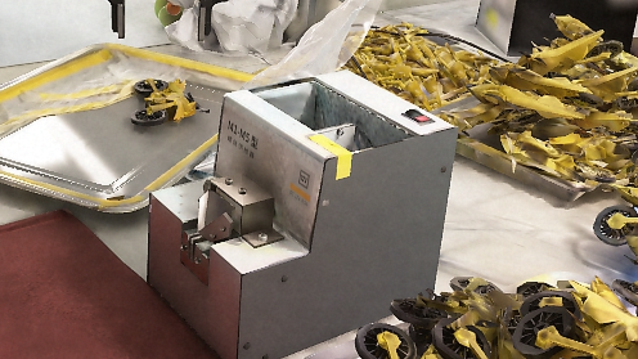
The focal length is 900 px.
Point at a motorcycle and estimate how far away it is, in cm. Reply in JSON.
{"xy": [616, 340], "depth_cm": 47.3}
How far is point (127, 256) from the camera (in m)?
0.707
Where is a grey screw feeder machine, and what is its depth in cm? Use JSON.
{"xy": [355, 225], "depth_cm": 59.6}
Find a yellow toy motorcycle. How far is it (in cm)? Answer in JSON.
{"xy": [179, 108], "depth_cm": 93.0}
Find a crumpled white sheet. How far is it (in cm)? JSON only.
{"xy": [290, 19], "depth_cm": 113.7}
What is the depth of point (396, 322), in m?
0.651
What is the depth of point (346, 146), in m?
0.652
